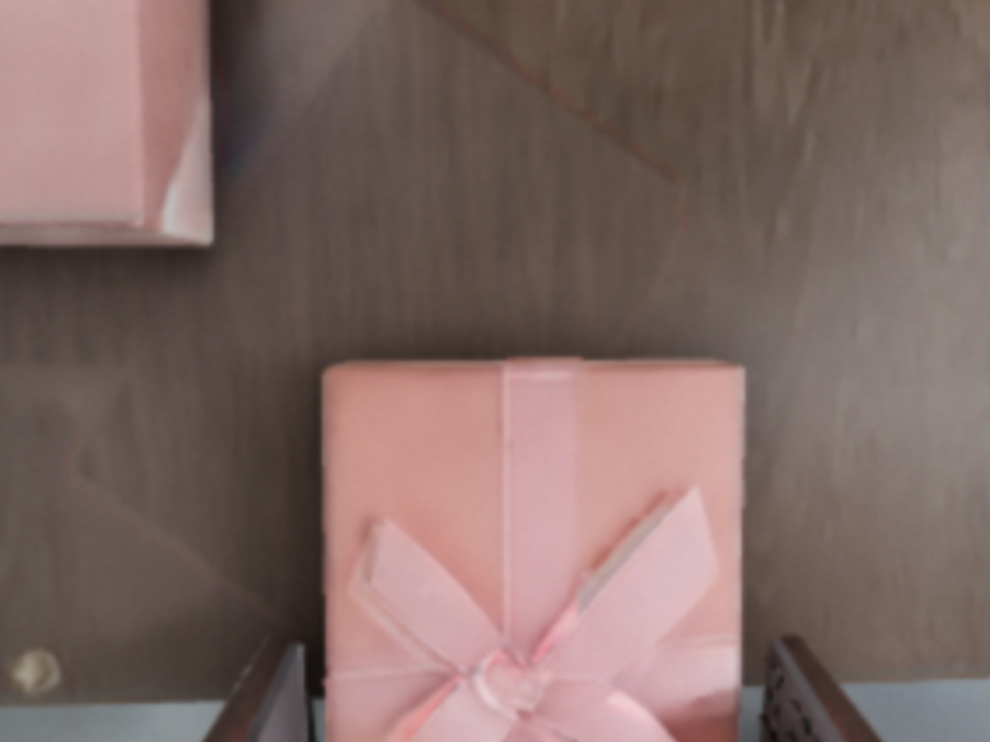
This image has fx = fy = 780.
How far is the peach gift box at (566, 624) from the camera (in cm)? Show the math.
Real size ≈ 7.0 cm
Edge pixels: (325, 624), (741, 624)
Size in the image = 741 − 325 = 416 px
Depth = focal length × real size ÷ size in the image = 780 × 7.0 ÷ 416 = 13.1 cm
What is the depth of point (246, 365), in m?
0.155
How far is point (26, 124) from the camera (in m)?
0.122
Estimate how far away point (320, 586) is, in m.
0.158
